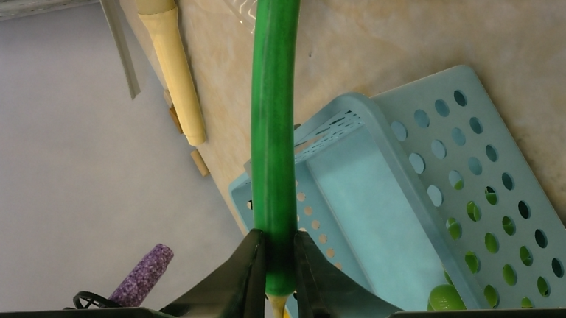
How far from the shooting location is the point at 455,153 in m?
0.157

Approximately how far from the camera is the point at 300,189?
0.344 metres

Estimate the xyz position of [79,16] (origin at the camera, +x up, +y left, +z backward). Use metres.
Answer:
(0.272, 0.389, -0.680)

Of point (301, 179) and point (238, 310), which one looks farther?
point (301, 179)

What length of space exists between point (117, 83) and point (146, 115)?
0.081 metres

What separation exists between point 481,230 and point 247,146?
33.9cm

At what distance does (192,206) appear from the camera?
64.9 centimetres

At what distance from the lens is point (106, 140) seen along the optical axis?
24.80 inches

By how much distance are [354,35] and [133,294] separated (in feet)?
1.291

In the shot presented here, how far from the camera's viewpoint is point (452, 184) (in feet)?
0.727

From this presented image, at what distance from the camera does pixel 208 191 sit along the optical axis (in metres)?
0.668

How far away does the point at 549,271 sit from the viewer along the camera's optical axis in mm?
161

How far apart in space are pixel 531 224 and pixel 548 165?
32 millimetres

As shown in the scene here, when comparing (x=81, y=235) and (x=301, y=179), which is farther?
(x=81, y=235)

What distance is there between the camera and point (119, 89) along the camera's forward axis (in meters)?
0.665

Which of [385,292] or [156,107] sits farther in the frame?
[156,107]

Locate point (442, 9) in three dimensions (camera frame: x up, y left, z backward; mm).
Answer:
(78, -83, -186)
